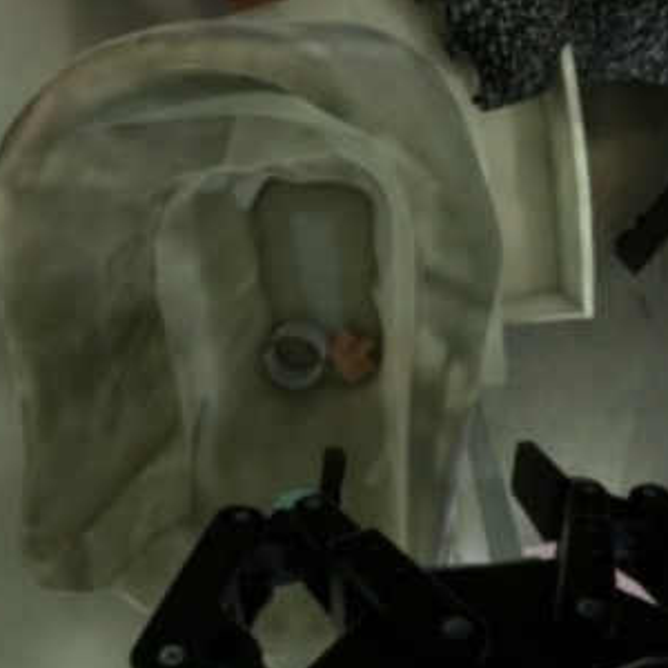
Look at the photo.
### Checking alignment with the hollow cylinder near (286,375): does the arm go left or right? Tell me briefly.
Should be left.

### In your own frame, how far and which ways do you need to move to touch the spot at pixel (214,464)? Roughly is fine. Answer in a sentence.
Travel 0.12 metres to the left, 0.06 metres down and 0.12 metres forward.

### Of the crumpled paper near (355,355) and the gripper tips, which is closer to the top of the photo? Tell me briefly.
The crumpled paper near (355,355) is nearer the top of the photo than the gripper tips.

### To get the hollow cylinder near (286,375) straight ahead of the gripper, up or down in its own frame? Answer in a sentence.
To aim directly at the hollow cylinder near (286,375), the end effector must shift, in its own frame, down.

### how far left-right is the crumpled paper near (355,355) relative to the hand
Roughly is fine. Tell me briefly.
Looks like 0.02 metres to the left.

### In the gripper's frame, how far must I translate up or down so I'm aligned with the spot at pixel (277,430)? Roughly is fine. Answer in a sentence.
The up/down move of the end effector in its own frame that lines it up with the spot at pixel (277,430) is 0.07 metres down.

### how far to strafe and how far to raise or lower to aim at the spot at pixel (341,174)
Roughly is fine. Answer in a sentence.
You'd go 0.03 metres to the left and 0.14 metres up.

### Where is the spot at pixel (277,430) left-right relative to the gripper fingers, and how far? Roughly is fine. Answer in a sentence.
That's 0.09 metres to the left.

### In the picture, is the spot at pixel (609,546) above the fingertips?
No.

